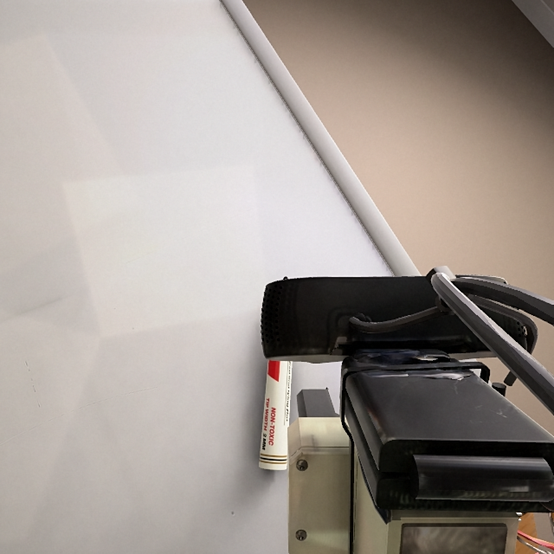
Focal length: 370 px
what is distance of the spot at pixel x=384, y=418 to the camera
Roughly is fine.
about 0.09m
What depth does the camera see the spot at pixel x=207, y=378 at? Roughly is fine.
about 0.25m
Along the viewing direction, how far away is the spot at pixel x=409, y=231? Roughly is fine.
about 1.21m
